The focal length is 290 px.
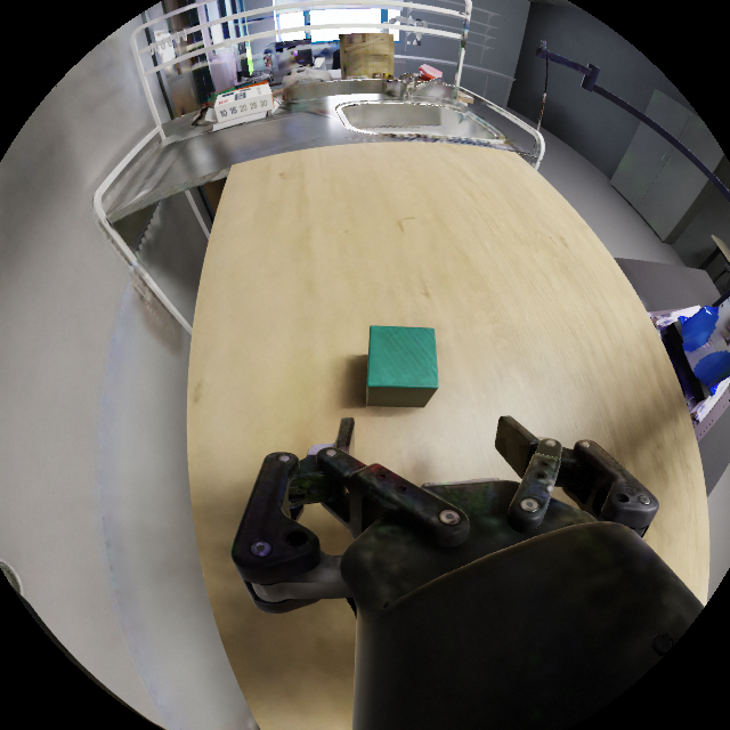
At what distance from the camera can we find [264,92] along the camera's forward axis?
21.13 inches

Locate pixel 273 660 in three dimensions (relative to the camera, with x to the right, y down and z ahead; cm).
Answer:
(-7.9, 25.4, 14.3)

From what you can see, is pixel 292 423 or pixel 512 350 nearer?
pixel 292 423

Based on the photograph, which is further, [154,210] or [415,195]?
[154,210]

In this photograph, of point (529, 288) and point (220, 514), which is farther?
point (529, 288)

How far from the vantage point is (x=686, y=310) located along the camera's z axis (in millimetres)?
384

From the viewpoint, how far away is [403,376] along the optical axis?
0.199m

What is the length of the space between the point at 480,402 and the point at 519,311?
0.123 metres

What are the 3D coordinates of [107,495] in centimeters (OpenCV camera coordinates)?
(-50.9, 25.9, 36.4)

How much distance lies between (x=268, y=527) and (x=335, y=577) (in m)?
0.023

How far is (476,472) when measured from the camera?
218 millimetres

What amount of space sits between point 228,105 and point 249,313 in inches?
31.01

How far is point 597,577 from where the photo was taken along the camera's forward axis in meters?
0.023

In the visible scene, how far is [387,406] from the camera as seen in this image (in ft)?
0.788

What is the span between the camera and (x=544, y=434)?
23.1cm

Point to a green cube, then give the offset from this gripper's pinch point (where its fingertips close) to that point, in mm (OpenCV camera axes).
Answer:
(395, 363), offset (-15, -37, 34)

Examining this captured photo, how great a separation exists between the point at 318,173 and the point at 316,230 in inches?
6.42

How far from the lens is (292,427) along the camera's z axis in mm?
234
